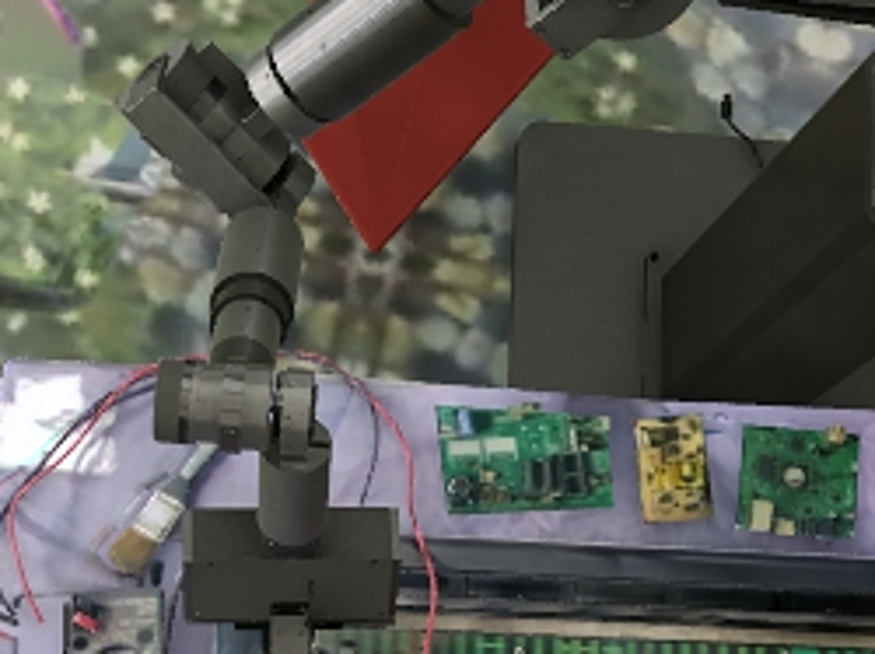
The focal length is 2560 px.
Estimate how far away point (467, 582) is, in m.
2.036
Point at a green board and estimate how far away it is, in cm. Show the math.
Location: (551, 473)
Opposite edges: (441, 461), (608, 454)
Span in the image = √((608 - 441)² + (461 - 454)²) = 167 px
Physical span ≈ 13.9 cm
Distance from the camera = focal length × physical span / span in the image = 2560 × 13.9 / 167 = 213.1 cm
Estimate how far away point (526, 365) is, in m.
2.784
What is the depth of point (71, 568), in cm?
202.7
